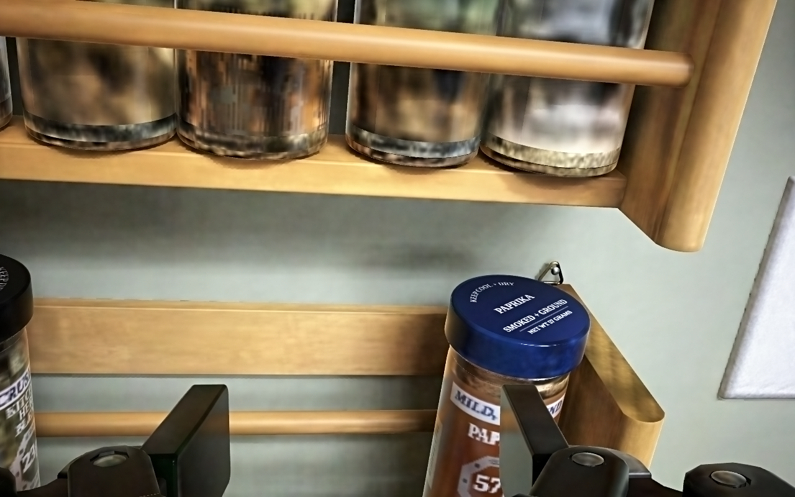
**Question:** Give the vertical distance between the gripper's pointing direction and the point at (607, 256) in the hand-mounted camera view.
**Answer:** 9 mm up

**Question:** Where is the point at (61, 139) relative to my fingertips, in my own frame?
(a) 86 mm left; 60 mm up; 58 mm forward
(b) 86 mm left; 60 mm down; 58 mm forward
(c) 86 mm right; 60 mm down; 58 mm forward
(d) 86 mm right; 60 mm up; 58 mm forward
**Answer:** a

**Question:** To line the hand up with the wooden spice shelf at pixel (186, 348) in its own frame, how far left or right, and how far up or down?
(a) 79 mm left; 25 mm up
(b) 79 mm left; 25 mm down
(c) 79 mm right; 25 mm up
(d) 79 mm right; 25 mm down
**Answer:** b

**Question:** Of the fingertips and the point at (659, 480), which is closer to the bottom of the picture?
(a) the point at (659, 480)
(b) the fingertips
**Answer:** a

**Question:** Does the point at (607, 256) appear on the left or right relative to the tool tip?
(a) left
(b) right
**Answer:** b

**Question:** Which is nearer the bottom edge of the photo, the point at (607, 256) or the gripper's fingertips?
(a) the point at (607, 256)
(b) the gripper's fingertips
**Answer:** b

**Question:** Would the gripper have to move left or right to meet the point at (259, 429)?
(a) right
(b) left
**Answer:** b

